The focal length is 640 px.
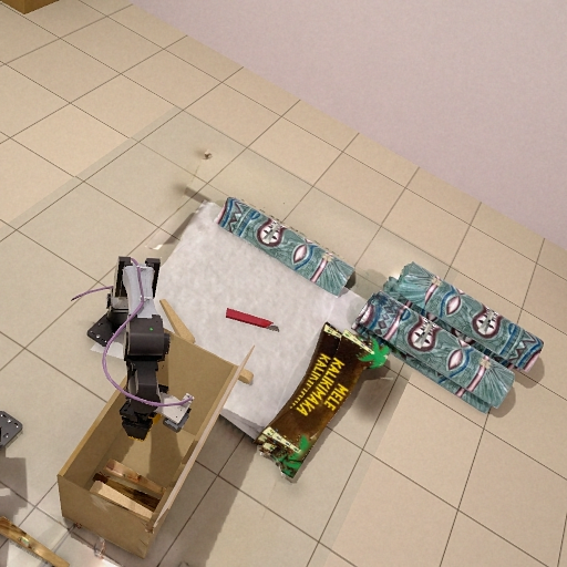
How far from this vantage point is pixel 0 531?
1.37m

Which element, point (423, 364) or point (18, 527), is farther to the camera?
point (423, 364)

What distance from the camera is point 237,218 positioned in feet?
7.12

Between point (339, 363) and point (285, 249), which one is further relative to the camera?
point (285, 249)

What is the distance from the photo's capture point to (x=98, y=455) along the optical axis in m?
1.51

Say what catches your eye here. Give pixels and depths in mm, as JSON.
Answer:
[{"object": "teal tiki face panel", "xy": [433, 347], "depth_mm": 1990}, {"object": "dark brown lettered sign", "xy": [323, 400], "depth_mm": 1798}, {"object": "red utility knife", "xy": [244, 318], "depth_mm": 1949}]

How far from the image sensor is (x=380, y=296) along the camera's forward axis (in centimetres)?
203.9

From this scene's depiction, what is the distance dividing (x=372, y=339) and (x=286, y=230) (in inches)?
18.90

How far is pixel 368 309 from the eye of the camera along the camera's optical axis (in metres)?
2.02

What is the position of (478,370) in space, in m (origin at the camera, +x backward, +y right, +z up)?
(-1.973, 0.602, -0.268)

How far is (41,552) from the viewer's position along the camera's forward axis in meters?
1.38

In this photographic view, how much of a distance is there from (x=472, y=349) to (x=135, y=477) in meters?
1.09

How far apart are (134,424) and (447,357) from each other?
1048 mm

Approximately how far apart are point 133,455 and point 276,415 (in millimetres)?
399

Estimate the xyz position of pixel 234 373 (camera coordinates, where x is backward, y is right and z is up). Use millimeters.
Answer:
(-1577, -121, -222)

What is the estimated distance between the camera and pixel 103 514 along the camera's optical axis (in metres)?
1.34

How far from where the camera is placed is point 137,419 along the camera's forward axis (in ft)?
4.32
